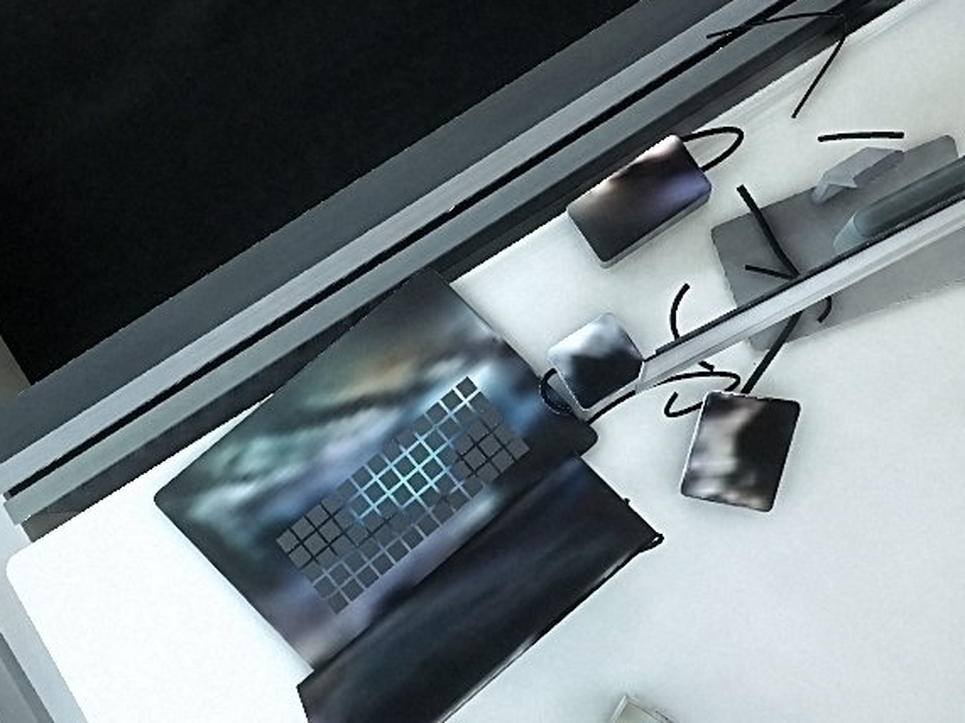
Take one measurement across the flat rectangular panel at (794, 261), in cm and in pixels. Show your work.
Actual size ≈ 13.1 cm
Edges: (773, 202), (819, 330)
Apparent size = √((819 − 773)² + (330 − 202)²) = 136 px
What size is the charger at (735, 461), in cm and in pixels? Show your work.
Actual size ≈ 10.7 cm
Edges: (723, 504), (754, 395)
Apparent size = √((754 − 723)² + (504 − 395)²) = 113 px
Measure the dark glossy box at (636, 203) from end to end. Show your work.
Actual size ≈ 13.1 cm
Edges: (581, 240), (696, 163)
Apparent size = √((696 − 581)² + (240 − 163)²) = 138 px
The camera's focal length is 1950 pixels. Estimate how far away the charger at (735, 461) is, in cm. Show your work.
Depth = focal length × actual size / apparent size = 1950 × 10.7 / 113 = 184.6 cm
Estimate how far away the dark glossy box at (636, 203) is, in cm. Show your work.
Depth = focal length × actual size / apparent size = 1950 × 13.1 / 138 = 185.1 cm
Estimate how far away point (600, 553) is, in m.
1.703
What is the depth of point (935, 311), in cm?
188.5
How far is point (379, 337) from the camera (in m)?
1.910
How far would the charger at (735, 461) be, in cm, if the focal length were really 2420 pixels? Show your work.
Depth = focal length × actual size / apparent size = 2420 × 10.7 / 113 = 229.2 cm
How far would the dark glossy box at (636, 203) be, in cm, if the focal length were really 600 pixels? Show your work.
Depth = focal length × actual size / apparent size = 600 × 13.1 / 138 = 57.0 cm
